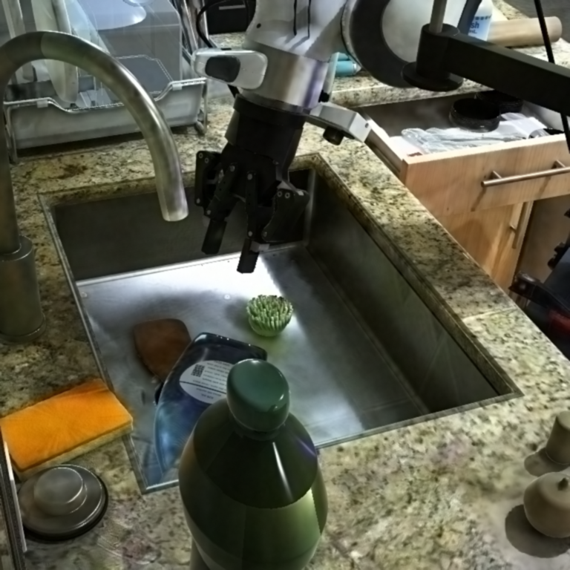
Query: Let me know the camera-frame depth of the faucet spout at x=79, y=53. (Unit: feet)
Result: 2.4 ft.
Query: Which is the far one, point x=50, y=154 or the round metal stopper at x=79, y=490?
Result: Point x=50, y=154.
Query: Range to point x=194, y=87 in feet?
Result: 4.3 ft.
